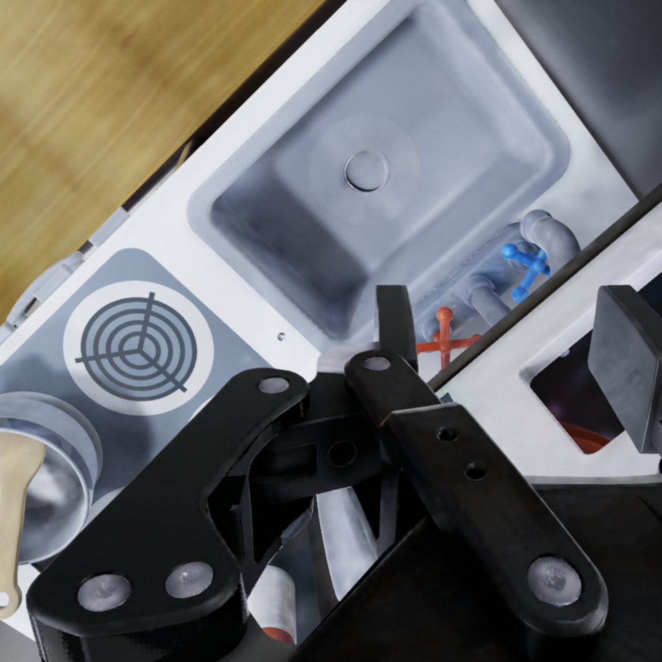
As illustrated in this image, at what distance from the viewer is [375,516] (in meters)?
0.122

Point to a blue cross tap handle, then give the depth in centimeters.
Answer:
(533, 263), 52.9 centimeters

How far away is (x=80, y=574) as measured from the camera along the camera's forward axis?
0.269 ft

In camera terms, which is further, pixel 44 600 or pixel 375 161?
pixel 375 161

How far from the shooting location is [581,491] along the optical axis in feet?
0.322

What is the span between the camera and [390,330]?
0.143 metres

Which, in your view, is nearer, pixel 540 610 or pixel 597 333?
pixel 540 610

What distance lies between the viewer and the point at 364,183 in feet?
2.045

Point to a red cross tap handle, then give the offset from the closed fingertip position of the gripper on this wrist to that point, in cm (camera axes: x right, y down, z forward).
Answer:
(442, 339), offset (4.5, 0.9, 37.3)

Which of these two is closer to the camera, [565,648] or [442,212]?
[565,648]

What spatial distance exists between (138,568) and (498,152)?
597 mm

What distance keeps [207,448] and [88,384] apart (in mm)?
517

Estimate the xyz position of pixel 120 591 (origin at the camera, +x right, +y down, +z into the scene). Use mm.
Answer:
(-23, 29, 80)

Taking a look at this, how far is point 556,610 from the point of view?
7.0cm

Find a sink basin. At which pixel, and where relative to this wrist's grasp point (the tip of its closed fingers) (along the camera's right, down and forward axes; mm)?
(390,174), offset (12, -131, 448)

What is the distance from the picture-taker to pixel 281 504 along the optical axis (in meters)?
0.128

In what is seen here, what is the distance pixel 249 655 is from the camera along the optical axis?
8.0cm

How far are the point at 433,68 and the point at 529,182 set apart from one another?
12.5 centimetres

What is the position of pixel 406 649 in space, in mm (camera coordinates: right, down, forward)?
(8, 32, 73)

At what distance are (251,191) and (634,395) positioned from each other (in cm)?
50.3
